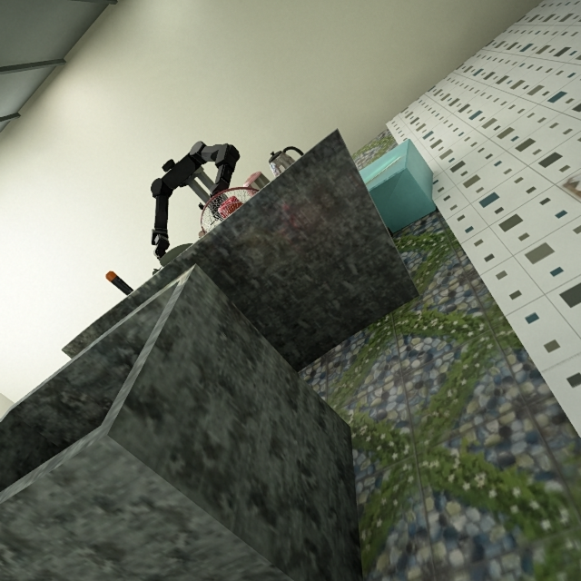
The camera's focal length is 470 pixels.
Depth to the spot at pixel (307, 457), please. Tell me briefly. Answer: Close to 5.2 ft.
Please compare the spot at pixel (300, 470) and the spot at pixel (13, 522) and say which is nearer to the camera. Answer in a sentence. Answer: The spot at pixel (13, 522) is closer to the camera.
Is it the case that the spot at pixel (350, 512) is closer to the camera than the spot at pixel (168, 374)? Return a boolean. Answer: false
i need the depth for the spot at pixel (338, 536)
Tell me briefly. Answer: 4.9 ft or so.
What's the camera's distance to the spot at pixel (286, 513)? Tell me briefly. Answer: Approximately 4.4 ft.
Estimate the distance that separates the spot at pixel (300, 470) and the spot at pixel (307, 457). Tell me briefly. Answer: Somewhere around 0.3 ft.
